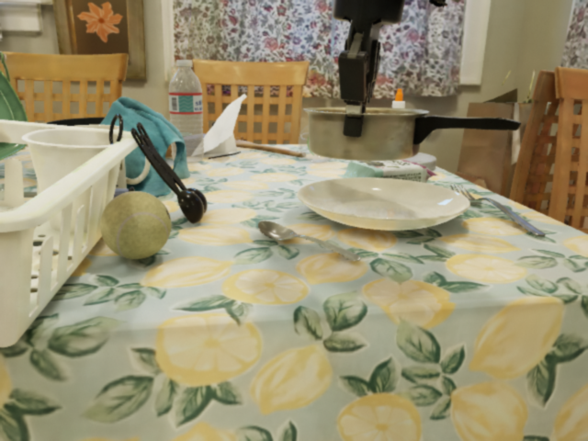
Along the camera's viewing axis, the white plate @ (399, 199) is 73.0 cm out.
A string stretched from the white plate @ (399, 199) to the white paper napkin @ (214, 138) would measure 48.7 cm.
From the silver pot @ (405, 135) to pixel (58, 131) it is 40.6 cm.
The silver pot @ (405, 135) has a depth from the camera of 61.5 cm.
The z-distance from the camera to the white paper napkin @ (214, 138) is 107.0 cm.
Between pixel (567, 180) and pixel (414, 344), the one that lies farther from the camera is pixel (567, 180).
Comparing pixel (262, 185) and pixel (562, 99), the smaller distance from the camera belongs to pixel (262, 185).
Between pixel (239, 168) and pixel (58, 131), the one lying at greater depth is pixel (239, 168).
